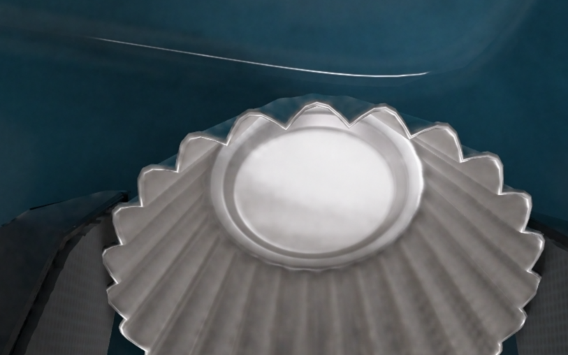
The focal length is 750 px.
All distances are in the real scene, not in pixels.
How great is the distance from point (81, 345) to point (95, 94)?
10.5 cm

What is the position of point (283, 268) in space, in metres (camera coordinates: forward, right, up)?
(0.117, 0.000, -0.014)

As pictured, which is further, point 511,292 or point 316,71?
point 316,71

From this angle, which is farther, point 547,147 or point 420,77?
point 420,77

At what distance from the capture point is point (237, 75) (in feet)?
0.610

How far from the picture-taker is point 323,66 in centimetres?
18.8

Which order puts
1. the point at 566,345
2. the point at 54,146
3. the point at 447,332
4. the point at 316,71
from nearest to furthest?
1. the point at 566,345
2. the point at 447,332
3. the point at 54,146
4. the point at 316,71

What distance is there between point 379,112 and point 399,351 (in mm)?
42

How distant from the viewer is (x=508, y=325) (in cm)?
9.7

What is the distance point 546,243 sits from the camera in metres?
0.089

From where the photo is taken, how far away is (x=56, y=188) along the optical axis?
0.514 feet

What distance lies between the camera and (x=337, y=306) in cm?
11.4

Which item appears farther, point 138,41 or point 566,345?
point 138,41

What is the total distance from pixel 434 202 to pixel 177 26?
97 mm

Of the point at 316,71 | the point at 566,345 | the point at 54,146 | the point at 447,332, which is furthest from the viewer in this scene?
the point at 316,71

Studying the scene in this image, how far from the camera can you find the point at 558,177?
16.2 centimetres

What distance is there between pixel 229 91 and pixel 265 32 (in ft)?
0.055

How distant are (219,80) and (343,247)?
8.3 centimetres

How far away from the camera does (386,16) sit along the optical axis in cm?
18.0

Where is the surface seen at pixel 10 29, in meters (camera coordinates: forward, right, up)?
(0.179, -0.066, 0.036)

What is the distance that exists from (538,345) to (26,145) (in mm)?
116

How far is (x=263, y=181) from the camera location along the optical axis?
4.15 inches

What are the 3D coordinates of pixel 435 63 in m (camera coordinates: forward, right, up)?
(0.188, 0.038, 0.028)
